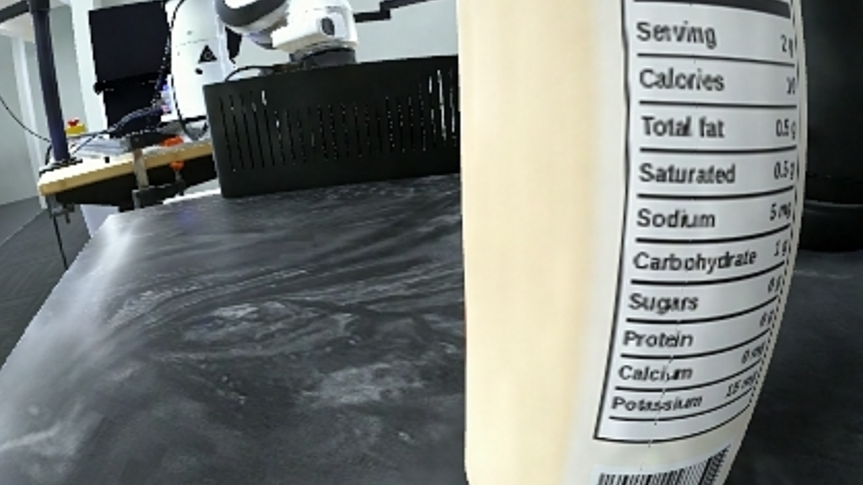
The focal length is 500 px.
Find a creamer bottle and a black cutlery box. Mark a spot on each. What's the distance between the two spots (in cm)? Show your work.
Creamer bottle: at (574, 358), depth ≈ 6.9 cm
Black cutlery box: at (321, 162), depth ≈ 45.3 cm
Offset in the image plane ≈ 11.3 cm
Depth offset = 45.3 - 6.9 = 38.4 cm
Total distance = √(offset in the image plane² + depth offset²) = √(11.3² + 38.4²) = 40.0 cm
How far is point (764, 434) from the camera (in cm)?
10.6
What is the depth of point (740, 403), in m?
0.065
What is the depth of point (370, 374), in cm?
17.4
